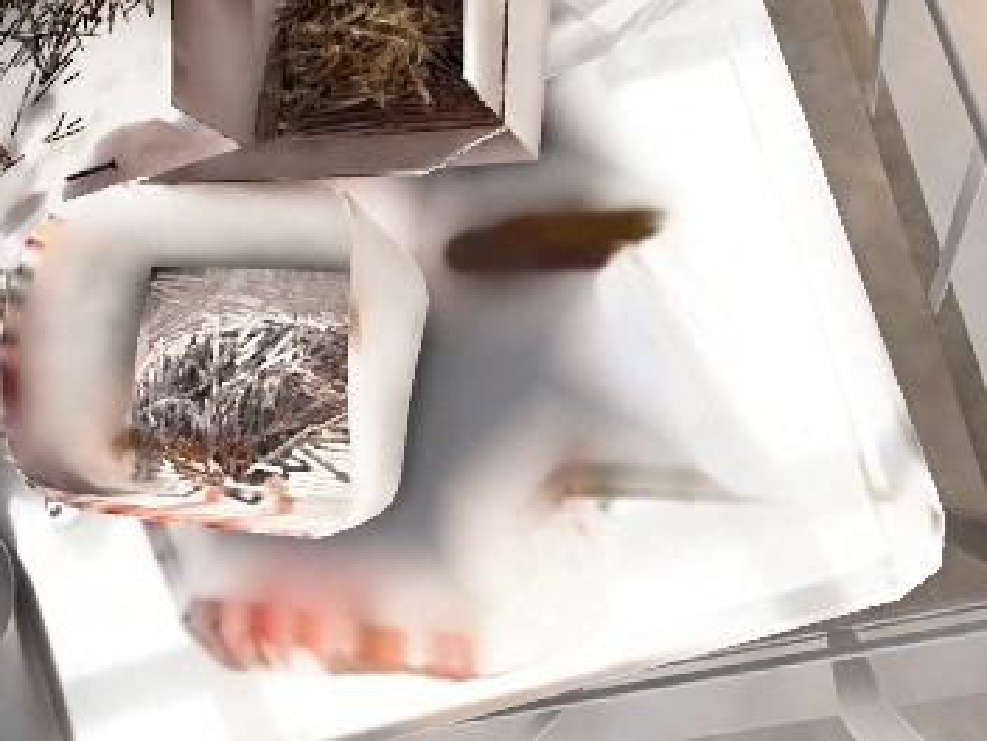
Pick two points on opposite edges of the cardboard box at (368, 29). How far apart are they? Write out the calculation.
Real size ≈ 15.7 cm
Endpoints: (171, 39), (549, 21)
Size in pixels = √((549 − 171)² + (39 − 21)²) = 378 px
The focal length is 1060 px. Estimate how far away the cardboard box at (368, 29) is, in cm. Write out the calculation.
Depth = focal length × real size ÷ size in pixels = 1060 × 15.7 ÷ 378 = 44.0 cm
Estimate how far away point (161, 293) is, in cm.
51.7
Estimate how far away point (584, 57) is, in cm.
46.4
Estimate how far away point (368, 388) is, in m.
0.418
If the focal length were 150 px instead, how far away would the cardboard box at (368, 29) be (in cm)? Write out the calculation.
Depth = focal length × real size ÷ size in pixels = 150 × 15.7 ÷ 378 = 6.2 cm
